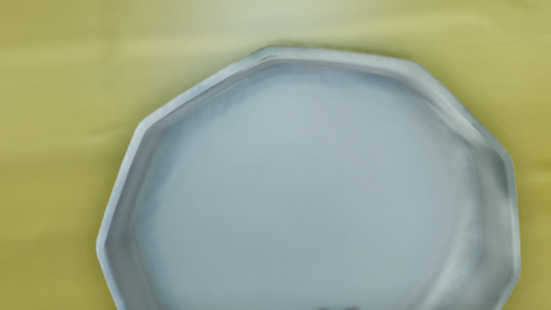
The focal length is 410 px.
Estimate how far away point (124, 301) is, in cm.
10.6
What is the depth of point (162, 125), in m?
0.099
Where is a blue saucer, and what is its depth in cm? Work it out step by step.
Pixel: (380, 202)
Edge pixels: (99, 230), (519, 230)
Apparent span = 519 - 99 = 420 px
True span ≈ 10.9 cm
Distance = focal length * true span / apparent span = 410 * 10.9 / 420 = 10.6 cm
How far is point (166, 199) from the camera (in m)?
0.112
